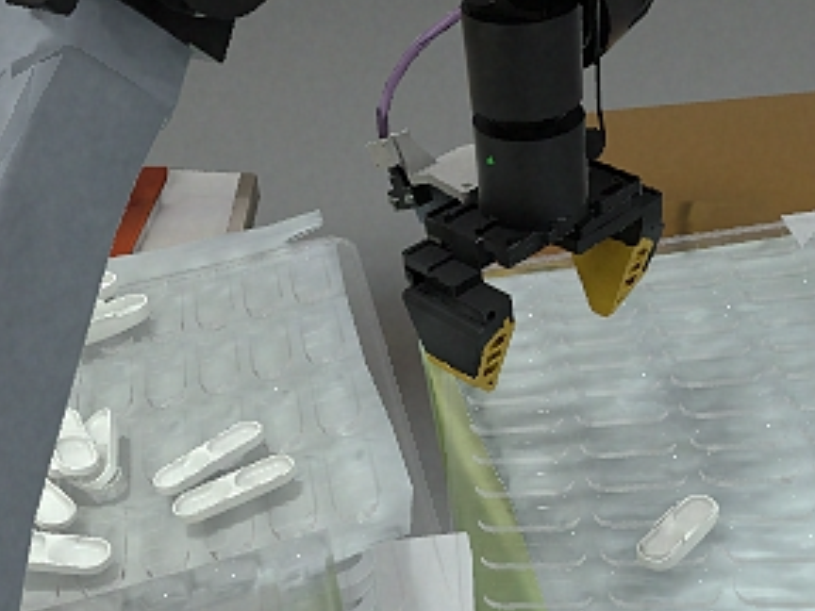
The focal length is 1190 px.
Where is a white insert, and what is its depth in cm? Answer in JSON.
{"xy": [196, 468], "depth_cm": 62.3}
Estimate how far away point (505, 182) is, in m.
0.59
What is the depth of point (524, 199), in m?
0.60
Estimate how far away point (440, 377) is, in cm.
93.2
